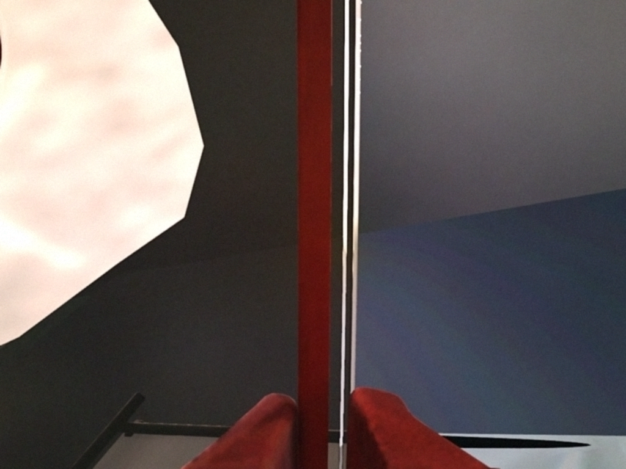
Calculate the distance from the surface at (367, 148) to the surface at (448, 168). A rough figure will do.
1 foot
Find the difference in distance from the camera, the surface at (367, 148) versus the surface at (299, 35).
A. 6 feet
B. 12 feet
A
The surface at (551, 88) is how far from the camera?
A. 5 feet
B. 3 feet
A
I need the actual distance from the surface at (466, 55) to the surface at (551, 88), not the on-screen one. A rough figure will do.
1 foot
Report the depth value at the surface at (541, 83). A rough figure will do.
5 feet
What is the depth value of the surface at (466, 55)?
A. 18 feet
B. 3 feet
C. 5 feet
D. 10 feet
C
